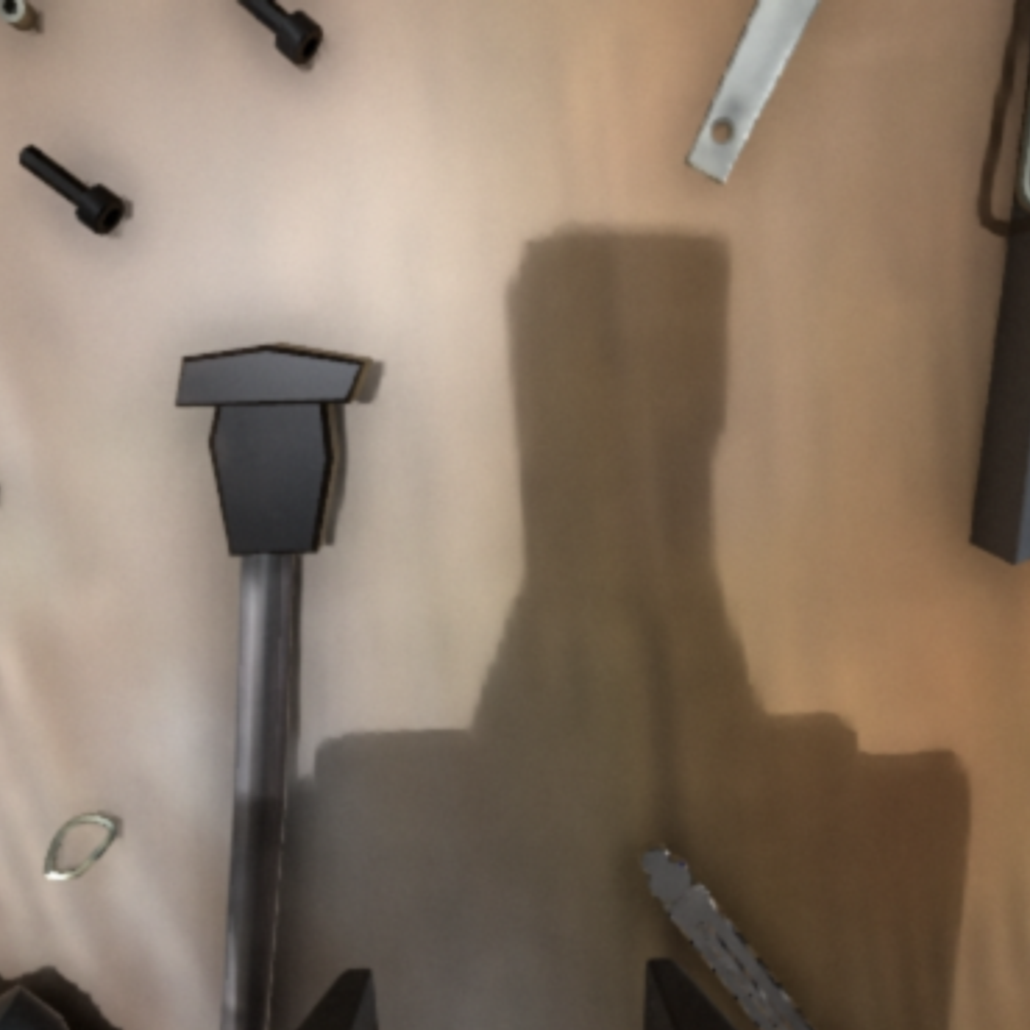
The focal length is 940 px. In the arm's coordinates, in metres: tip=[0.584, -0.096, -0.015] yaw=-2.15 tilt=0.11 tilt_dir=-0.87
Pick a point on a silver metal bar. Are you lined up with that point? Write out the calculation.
Silver metal bar: pixel (711, 157)
Where the gripper would land: (498, 831)
Error right in the image ≈ 0.029 m
Error up in the image ≈ 0.092 m
Image right, in the arm's axes = (cos(yaw), sin(yaw)) = (cos(-2.15), sin(-2.15)) = (-0.547, -0.837)
Image up, in the arm's axes = (-sin(yaw), cos(yaw)) = (0.837, -0.547)
Move = error right × image right + error up × image up = 0.029 × (-0.547, -0.837) + 0.092 × (0.837, -0.547) = (0.061, -0.075) m
Target = tip + move = (0.584, -0.096) + (0.061, -0.075) = (0.645, -0.171) m
Length of the move = √(0.061² + (-0.075)²) = 0.097 m
Lined up (within 0.02 m)? 0.097 ≥ 0.02, so no
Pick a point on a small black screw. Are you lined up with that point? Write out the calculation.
Small black screw: pixel (93, 199)
Where the gripper would land: (498, 831)
Error right in the image ≈ -0.046 m
Error up in the image ≈ 0.088 m
Image right, in the arm's axes = (cos(yaw), sin(yaw)) = (cos(-2.15), sin(-2.15)) = (-0.547, -0.837)
Image up, in the arm's axes = (-sin(yaw), cos(yaw)) = (0.837, -0.547)
Move = error right × image right + error up × image up = -0.046 × (-0.547, -0.837) + 0.088 × (0.837, -0.547) = (0.099, -0.010) m
Target = tip + move = (0.584, -0.096) + (0.099, -0.010) = (0.683, -0.106) m
Length of the move = √(0.099² + (-0.010)²) = 0.100 m
Lined up (within 0.02 m)? 0.100 ≥ 0.02, so no
